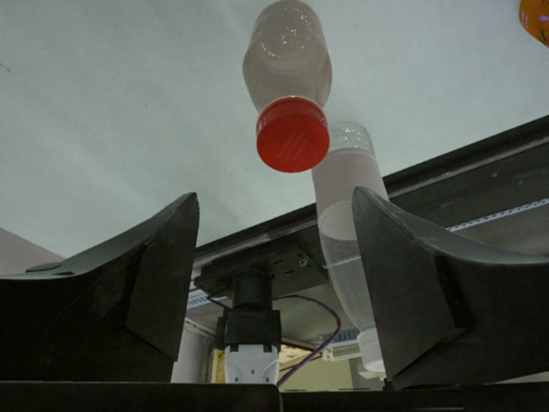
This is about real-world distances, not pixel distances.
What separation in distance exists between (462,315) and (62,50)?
0.34 m

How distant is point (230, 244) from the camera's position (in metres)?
0.54

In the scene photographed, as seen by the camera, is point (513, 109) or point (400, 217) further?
point (513, 109)

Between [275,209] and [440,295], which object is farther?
[275,209]

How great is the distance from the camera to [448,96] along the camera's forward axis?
1.047ft

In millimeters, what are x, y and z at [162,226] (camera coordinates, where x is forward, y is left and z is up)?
(107, 37, -7)

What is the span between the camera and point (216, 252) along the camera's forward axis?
53.5 cm

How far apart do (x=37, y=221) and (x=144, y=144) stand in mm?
231

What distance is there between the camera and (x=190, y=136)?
0.35 meters

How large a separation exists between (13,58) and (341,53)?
0.941 ft

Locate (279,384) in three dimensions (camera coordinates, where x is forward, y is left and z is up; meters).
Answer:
(0.408, -0.006, -0.223)

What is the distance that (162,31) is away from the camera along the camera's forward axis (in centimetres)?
26.9

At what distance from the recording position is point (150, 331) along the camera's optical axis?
0.10 metres

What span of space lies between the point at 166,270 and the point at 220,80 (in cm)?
23.7

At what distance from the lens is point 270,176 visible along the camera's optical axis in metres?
0.40

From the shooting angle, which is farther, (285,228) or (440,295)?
(285,228)

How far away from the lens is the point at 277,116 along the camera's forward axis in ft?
0.53
